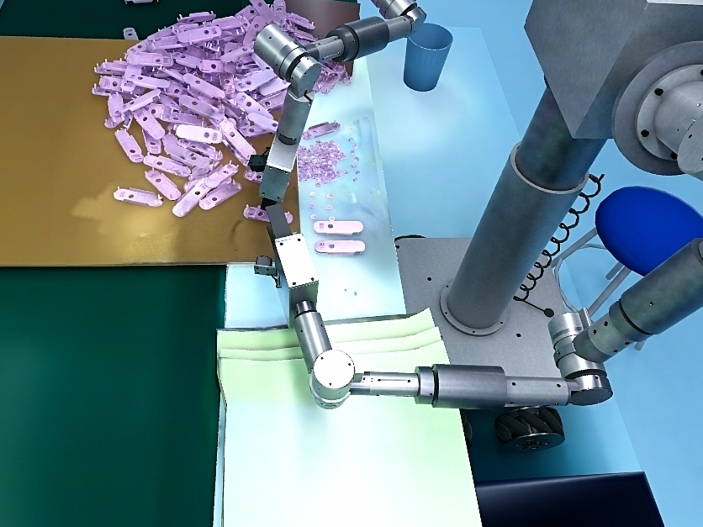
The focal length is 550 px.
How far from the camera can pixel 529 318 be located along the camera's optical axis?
1536 mm

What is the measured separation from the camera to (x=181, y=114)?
1152 millimetres

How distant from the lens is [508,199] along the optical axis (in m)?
1.12

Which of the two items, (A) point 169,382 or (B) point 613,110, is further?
(A) point 169,382

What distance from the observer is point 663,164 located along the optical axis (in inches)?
28.77

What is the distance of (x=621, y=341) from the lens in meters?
0.72

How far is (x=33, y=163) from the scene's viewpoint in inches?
43.03

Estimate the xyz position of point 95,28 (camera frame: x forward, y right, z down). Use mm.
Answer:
(1393, -654, -599)

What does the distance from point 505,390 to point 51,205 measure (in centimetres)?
88.0

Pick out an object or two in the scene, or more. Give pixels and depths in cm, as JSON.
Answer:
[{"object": "pink button", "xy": [314, 167], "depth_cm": 115.6}, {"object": "lilac plastic strip", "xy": [184, 204], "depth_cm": 106.0}]

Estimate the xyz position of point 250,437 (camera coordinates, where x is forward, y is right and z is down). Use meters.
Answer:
(0.816, -0.151, 0.260)

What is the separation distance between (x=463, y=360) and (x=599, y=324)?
722 mm

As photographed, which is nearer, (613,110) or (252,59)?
(613,110)

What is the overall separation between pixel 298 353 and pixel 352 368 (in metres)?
0.23

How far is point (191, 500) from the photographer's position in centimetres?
78.8

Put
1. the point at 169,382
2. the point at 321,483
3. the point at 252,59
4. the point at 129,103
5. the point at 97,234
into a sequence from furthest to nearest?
1. the point at 252,59
2. the point at 129,103
3. the point at 97,234
4. the point at 169,382
5. the point at 321,483

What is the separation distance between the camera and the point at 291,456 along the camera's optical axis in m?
0.81

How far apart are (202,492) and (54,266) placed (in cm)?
49.6
